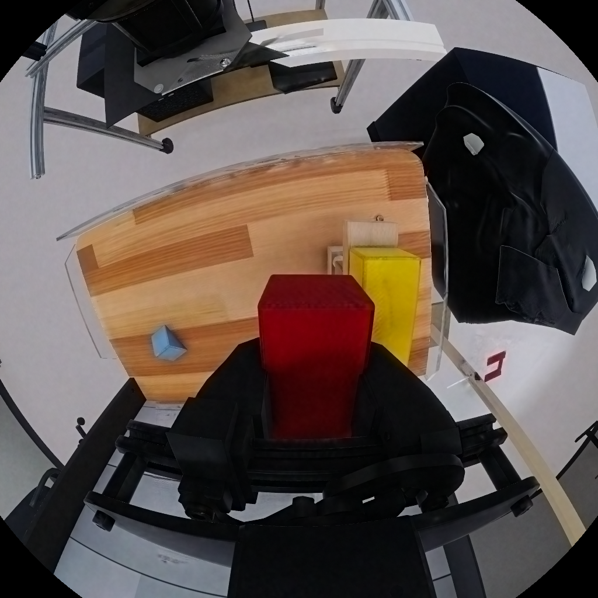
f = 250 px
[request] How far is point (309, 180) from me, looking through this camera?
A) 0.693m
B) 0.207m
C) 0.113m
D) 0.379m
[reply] B
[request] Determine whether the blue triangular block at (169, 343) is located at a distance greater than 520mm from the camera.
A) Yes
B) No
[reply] B
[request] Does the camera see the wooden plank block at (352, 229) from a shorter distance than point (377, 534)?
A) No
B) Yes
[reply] A
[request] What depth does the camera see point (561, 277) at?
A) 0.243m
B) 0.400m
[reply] A
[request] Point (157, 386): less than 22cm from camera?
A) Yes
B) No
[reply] B
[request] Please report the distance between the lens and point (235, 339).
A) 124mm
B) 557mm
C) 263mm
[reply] C
